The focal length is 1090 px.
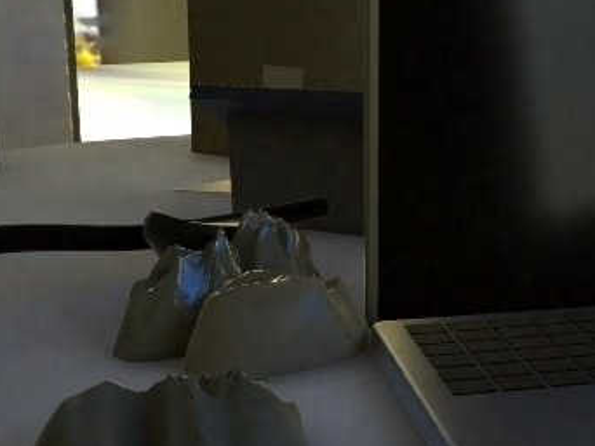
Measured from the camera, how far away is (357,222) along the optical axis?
0.82 m

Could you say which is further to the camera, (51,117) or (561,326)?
(51,117)

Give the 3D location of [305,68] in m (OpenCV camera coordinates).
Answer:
(0.009, -0.161, 1.154)

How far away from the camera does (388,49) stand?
56.0 centimetres

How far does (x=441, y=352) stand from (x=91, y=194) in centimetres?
61.2

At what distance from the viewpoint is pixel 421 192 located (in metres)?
0.56

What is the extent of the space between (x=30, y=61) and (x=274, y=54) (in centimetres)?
156.9

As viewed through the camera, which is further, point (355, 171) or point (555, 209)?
point (355, 171)

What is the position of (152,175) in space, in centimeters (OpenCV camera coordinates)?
(-15.1, -5.0, 115.6)

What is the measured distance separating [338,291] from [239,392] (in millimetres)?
149

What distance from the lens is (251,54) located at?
1.21m

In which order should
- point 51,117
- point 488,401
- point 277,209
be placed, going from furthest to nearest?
point 51,117 → point 277,209 → point 488,401

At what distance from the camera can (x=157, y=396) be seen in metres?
0.39

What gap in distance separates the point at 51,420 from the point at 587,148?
326mm

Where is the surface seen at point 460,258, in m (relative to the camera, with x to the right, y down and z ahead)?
(0.084, 0.018, 0.561)

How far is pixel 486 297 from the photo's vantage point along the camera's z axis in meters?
0.56

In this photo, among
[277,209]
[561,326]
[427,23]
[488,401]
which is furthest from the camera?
[277,209]

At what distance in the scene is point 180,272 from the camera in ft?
1.76

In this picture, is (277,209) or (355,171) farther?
(355,171)

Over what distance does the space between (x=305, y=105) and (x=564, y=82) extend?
0.27m

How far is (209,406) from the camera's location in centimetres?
38.6

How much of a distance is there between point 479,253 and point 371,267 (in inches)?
2.27

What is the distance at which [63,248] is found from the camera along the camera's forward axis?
1.958 feet
